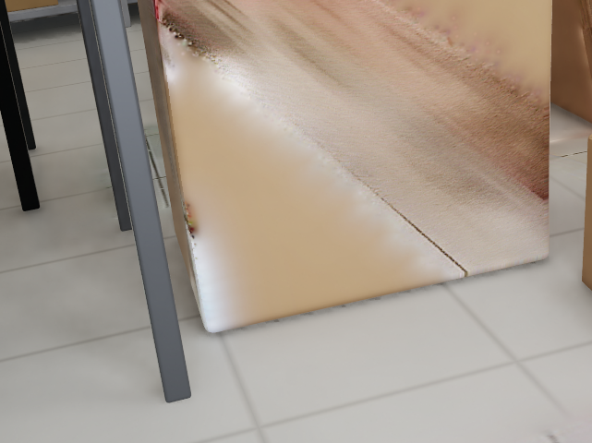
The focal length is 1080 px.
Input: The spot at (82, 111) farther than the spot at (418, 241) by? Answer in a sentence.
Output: The difference in camera distance, the spot at (82, 111) minus the spot at (418, 241), is 1.13 meters.
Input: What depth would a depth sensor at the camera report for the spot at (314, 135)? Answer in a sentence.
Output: Measured from the camera, the spot at (314, 135) is 1.32 meters away.
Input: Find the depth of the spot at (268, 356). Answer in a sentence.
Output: Looking through the camera, the spot at (268, 356) is about 1.31 meters away.
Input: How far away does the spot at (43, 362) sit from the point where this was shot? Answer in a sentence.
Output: The distance between the camera and the spot at (43, 362) comes out to 1.38 meters.
